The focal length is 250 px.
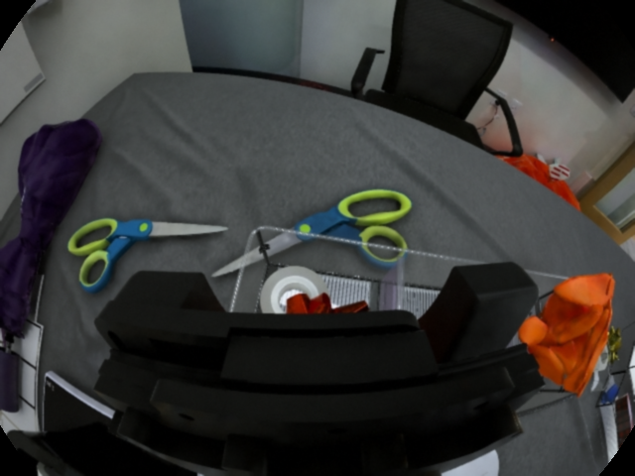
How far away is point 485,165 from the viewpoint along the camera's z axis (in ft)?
1.052

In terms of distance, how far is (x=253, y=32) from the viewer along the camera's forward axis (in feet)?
4.157

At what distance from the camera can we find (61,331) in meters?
0.158

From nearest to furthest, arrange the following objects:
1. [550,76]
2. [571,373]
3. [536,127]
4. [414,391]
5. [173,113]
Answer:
1. [414,391]
2. [571,373]
3. [173,113]
4. [550,76]
5. [536,127]

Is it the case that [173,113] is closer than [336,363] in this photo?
No

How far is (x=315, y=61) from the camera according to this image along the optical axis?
1372mm

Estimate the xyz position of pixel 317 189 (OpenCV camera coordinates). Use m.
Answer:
(0.001, -0.050, 0.258)

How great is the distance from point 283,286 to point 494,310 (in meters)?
0.163

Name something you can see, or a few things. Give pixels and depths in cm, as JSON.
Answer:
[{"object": "blue-green scissors", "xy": [323, 227], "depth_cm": 23.1}, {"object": "purple umbrella", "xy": [62, 169], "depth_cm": 20.2}]

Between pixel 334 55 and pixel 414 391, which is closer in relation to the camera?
pixel 414 391

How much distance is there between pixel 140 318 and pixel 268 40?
1.858 metres

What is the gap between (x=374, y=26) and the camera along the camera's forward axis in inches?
41.23

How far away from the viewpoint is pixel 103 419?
0.392 ft

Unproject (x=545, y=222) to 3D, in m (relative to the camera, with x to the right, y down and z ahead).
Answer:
(0.355, -0.024, 0.283)

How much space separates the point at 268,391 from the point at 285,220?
217 mm

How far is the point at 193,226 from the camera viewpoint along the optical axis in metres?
0.224

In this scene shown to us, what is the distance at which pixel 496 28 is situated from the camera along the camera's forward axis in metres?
0.530

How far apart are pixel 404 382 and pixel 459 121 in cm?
112.3
